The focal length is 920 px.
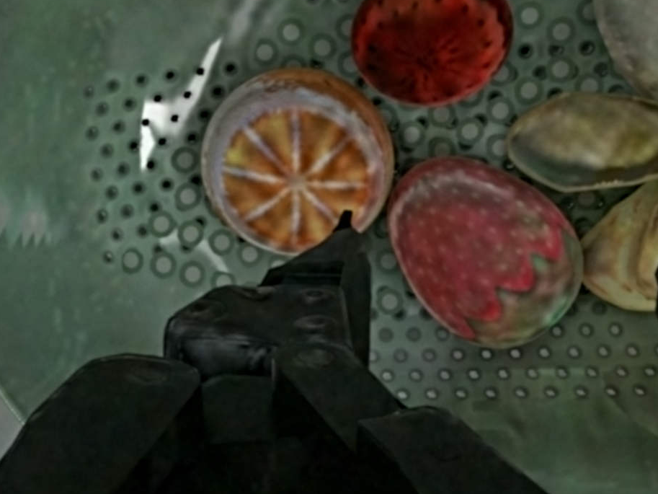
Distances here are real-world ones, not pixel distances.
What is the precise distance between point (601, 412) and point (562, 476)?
3.3cm

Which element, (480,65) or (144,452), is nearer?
(144,452)

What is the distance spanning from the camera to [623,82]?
0.940 ft

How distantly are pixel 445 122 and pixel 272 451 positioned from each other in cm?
20.2

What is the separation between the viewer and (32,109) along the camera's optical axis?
0.246 m

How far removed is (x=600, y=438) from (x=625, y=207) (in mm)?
68

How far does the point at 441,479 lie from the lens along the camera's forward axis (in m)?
0.075

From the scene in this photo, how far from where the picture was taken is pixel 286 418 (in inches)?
4.19

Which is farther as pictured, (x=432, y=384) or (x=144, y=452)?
(x=432, y=384)

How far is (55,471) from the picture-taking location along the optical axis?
0.083 meters

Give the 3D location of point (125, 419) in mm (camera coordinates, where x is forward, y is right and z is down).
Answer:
(94, -21, 18)

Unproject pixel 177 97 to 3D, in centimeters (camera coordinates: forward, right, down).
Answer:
(28.4, -4.7, -4.7)

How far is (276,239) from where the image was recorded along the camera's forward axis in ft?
0.879

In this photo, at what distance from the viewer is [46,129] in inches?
10.10

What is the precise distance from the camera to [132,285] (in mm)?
287

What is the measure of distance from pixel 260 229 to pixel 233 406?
15.7 centimetres
